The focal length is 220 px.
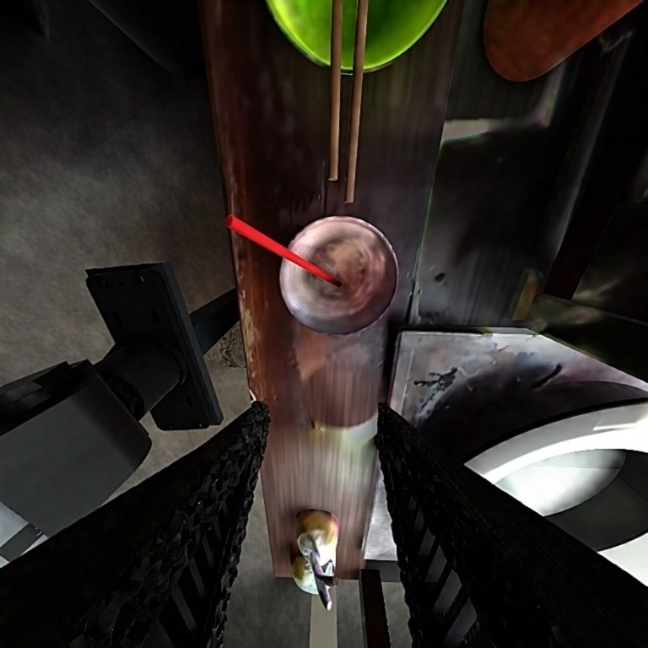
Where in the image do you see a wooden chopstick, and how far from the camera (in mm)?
(360,8), 122 mm

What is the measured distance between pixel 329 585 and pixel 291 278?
39.6cm

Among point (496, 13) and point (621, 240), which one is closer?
point (496, 13)

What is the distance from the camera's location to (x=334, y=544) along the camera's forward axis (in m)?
0.360

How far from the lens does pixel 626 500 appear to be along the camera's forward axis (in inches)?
12.81

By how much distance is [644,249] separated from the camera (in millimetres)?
160

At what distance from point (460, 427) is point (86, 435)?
1.211 ft

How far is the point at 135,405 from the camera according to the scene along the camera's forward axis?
195 mm

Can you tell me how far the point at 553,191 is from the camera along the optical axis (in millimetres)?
201

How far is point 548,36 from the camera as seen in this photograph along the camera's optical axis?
0.446ft

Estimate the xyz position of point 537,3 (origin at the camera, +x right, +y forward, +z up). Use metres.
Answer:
(0.123, 0.128, 0.185)

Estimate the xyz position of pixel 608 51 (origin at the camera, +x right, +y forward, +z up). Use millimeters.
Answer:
(212, 165, 203)

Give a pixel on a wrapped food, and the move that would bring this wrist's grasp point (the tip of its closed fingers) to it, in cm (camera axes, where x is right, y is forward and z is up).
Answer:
(320, 529), offset (-0.5, 26.7, -29.8)

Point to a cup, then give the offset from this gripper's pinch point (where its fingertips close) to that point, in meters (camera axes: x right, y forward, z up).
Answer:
(339, 292), offset (0.018, 0.142, 0.074)

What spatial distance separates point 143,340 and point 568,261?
0.432 m

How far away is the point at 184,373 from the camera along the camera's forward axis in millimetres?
243

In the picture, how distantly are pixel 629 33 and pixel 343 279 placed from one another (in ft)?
0.868

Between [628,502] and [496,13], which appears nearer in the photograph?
[496,13]

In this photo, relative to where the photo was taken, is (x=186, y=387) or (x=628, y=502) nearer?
(x=186, y=387)

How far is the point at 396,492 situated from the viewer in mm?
73
